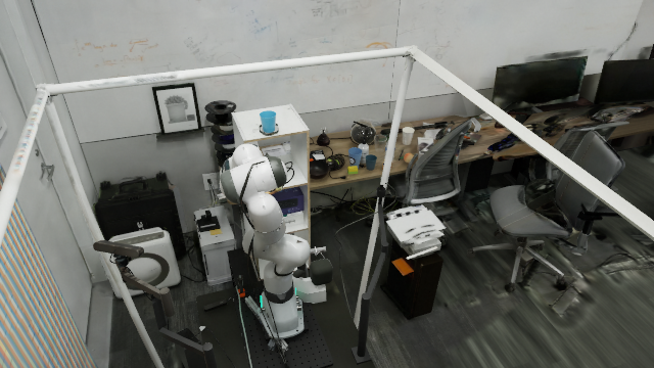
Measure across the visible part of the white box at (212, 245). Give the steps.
Physical size ~ 23.1 cm
Edge pixels: (200, 248), (235, 241)
Size in the image = sqrt((235 - 200)**2 + (248 - 241)**2) = 36 px
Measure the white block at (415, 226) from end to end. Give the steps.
Physical size ~ 33.3 cm
Edge pixels: (403, 208), (433, 253)
Size in the image = sqrt((433 - 403)**2 + (253 - 208)**2) = 54 px
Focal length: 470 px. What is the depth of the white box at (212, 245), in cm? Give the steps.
Depth = focal length * physical size / size in the image = 470 * 23.1 / 36 = 301.6 cm
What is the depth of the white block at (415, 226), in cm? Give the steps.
Depth = focal length * physical size / size in the image = 470 * 33.3 / 54 = 289.8 cm
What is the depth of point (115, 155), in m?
3.142
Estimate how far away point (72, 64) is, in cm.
274.4
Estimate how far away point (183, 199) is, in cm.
349.9
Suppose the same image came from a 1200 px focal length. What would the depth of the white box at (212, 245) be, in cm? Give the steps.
Depth = focal length * physical size / size in the image = 1200 * 23.1 / 36 = 770.0 cm
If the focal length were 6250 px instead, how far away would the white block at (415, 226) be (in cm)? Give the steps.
Depth = focal length * physical size / size in the image = 6250 * 33.3 / 54 = 3854.2 cm
